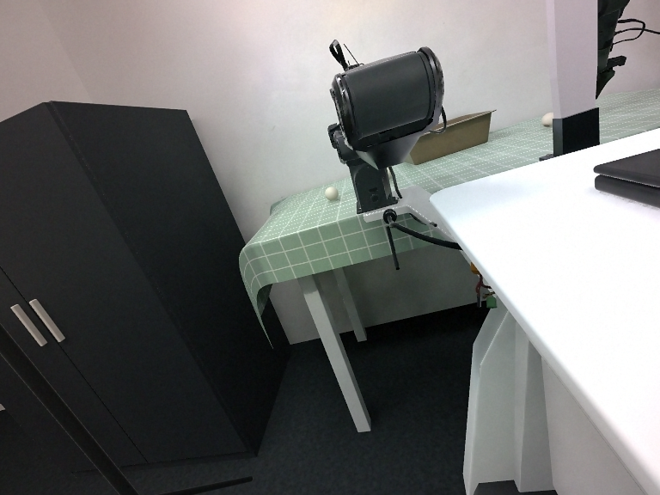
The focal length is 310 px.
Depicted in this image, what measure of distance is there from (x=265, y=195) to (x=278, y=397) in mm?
845

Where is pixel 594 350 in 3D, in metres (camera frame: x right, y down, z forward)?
(0.093, 0.036, 0.107)

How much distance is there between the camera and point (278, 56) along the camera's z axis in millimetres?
1116

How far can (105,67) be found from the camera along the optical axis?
3.825 ft

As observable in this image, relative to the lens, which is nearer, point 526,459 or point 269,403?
point 526,459

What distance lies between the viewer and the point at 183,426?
99.5 centimetres

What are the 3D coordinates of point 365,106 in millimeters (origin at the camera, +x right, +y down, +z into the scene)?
(32, -127, 276)

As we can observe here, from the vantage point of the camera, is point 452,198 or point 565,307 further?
point 452,198

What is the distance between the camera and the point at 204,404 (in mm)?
945

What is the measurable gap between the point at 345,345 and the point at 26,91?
1687 mm

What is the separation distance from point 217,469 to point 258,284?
75.2 cm

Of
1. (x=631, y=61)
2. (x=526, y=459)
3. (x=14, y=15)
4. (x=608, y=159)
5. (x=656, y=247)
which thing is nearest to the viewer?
(x=656, y=247)

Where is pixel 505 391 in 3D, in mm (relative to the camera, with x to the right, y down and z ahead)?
(304, 249, 531)

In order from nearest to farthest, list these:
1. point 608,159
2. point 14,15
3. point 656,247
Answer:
1. point 656,247
2. point 608,159
3. point 14,15

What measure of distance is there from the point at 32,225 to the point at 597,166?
108.4 centimetres

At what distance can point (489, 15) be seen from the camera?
1.033 m

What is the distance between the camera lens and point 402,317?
1483 millimetres

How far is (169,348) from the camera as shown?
2.864 ft

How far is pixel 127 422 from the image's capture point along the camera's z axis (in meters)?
1.018

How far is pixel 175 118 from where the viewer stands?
108.3 centimetres

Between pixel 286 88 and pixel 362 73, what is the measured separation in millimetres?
998

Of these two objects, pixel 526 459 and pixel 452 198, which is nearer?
pixel 452 198

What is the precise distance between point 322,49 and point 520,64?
27.47 inches
